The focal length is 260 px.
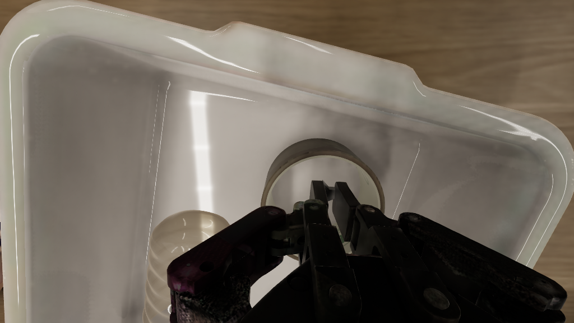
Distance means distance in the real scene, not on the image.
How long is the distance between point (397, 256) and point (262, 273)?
0.192 feet

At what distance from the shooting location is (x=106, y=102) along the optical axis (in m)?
0.157

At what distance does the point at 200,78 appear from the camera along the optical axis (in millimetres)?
190

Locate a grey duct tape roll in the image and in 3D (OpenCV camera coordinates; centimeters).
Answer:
(367, 193), at (6.2, 2.5, 20.0)

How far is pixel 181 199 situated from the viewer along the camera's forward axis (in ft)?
0.740

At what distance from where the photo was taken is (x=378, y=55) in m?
0.197

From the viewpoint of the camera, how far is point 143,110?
0.636ft

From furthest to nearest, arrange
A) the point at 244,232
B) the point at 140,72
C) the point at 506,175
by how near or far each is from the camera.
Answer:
1. the point at 140,72
2. the point at 506,175
3. the point at 244,232

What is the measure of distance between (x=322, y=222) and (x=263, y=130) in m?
0.115

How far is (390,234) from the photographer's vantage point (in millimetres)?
100

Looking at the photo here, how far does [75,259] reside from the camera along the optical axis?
164 millimetres

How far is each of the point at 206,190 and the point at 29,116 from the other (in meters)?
0.126

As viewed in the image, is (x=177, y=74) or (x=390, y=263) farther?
(x=177, y=74)

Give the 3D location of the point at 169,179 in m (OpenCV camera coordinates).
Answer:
(-0.101, 0.015, 0.221)

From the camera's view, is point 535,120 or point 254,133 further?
point 254,133

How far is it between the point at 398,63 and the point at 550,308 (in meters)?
0.099

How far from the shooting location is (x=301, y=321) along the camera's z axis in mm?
69

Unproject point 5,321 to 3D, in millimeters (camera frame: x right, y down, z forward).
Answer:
(-152, 87, 140)
